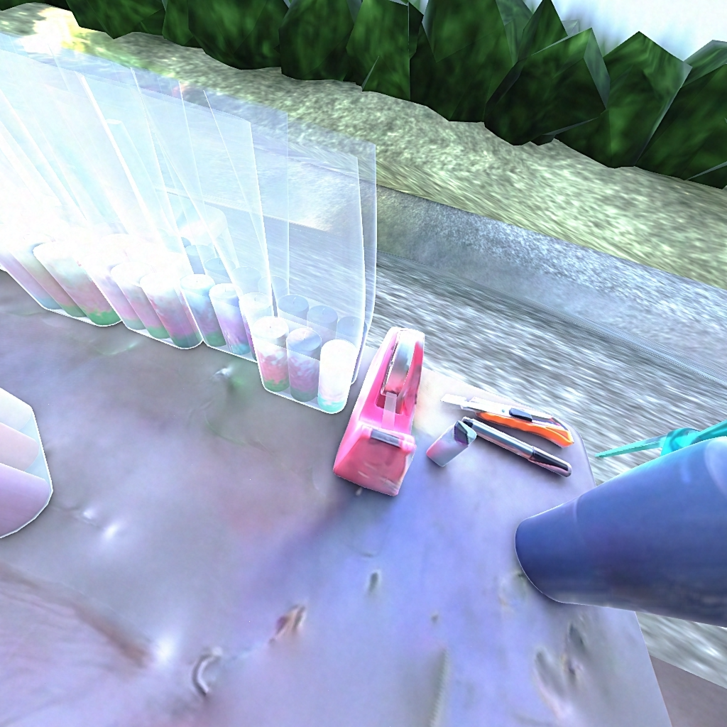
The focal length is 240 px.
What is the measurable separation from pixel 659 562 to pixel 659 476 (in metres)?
0.052

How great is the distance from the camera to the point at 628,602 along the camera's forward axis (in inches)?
7.00

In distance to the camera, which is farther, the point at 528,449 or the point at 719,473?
the point at 528,449

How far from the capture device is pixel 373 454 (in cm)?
22.5

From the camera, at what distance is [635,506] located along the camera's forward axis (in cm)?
16.7

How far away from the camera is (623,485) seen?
0.182 metres

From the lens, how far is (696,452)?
0.499ft

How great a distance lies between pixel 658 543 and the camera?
153 millimetres

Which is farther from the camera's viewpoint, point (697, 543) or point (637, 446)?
point (637, 446)

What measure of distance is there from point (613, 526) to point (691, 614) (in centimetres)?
5.0

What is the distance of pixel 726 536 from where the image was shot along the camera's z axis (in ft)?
0.420

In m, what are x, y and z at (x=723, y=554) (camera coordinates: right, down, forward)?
(0.191, 0.101, 0.129)

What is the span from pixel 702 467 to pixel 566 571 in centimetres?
13.6

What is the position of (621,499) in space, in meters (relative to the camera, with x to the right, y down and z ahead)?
(0.188, 0.099, 0.177)

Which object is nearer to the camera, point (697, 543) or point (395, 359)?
point (697, 543)

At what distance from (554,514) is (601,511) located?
5.6cm

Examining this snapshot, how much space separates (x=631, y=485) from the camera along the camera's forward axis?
17.6cm
